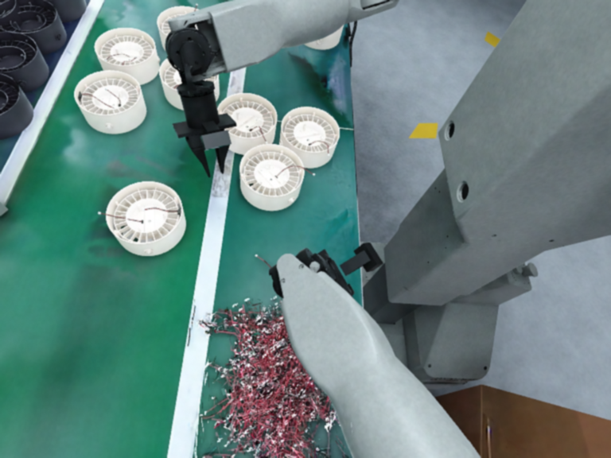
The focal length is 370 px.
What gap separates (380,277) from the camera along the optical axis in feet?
3.652

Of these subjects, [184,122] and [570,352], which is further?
[570,352]

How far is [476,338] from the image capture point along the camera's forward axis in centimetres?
112.4

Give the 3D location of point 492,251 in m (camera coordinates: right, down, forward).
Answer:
(0.334, 0.041, 0.664)

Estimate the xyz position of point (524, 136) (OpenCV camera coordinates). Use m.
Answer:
(0.255, -0.108, 0.430)

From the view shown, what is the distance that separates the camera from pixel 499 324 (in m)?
1.610

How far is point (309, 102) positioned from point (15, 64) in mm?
718

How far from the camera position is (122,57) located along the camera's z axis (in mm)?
960

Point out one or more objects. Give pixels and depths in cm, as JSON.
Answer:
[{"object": "white housing", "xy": [270, 184], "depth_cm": 83.7}]

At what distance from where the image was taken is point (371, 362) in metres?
0.379

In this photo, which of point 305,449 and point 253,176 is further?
point 253,176

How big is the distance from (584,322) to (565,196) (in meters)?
1.559

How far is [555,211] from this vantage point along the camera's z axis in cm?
53.8

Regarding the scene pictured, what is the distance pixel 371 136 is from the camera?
2.003m

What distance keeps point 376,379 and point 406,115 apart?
6.532 feet

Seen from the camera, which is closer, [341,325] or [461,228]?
[341,325]

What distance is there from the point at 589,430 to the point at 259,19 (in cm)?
131.3

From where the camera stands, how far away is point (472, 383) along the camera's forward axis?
1475mm
